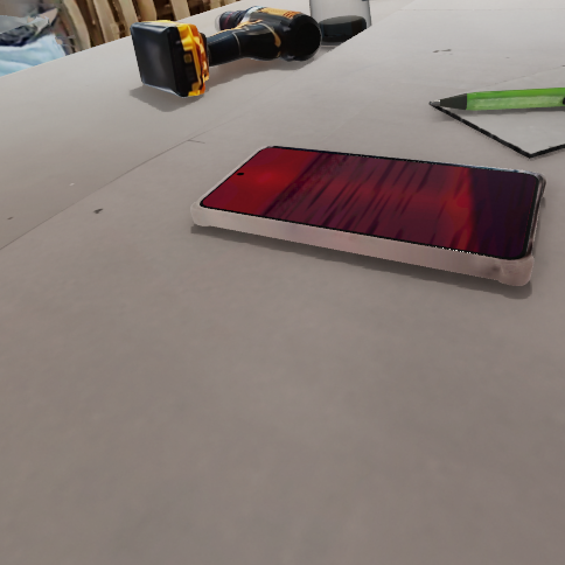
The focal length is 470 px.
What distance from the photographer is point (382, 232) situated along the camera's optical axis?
0.209 m

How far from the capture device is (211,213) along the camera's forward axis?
0.245 metres

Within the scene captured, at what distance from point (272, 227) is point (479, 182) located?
0.107 meters

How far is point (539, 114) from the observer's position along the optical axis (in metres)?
0.298

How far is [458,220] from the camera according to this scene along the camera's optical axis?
208mm

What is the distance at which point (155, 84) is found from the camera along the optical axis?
21.35 inches

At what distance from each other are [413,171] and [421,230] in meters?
0.057

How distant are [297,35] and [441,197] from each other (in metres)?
0.409

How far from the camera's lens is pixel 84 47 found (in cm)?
179.2

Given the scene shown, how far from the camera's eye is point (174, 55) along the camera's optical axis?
0.482 meters

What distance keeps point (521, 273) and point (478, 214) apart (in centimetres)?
4.1

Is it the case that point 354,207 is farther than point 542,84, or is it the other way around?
point 542,84

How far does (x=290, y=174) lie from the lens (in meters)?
0.264

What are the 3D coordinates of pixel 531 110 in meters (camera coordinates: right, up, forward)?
(0.171, 0.119, 0.305)

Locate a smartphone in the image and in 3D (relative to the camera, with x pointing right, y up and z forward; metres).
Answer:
[492,229], at (0.092, 0.024, 0.199)

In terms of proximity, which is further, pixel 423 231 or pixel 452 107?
pixel 452 107

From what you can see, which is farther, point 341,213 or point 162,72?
point 162,72

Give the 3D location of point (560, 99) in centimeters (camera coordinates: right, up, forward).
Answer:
(18.7, 12.3, 29.7)
